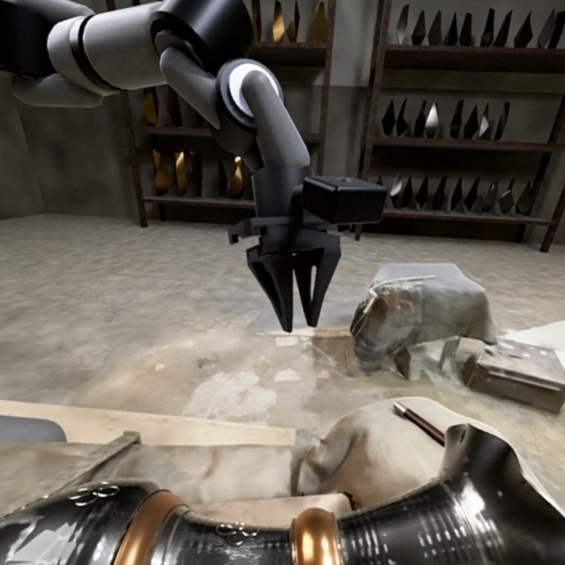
Q1. Figure out the depth difference between point (416, 344) and the closer point (474, 484)
A1. 0.625 m

Q2. Is it the case that the cloth covered stand at (398, 301) is closer to the camera than point (50, 263)?
A2. Yes

Q3. How far does the brown box at (533, 367) lie from the point of view of this shot?
A3. 0.697 m

Q4. point (158, 68) or point (108, 396) nearer to camera
A4. Point (158, 68)

Q5. I want to know how far point (220, 89) is from the camera.
A5. 0.226 m

Q6. What's the straight distance from the brown box at (533, 367) over to point (50, 263)?
A6. 2.157 m

Q7. how far away is point (416, 344) from the cloth covered stand at (398, 301)
A7. 0.130 m

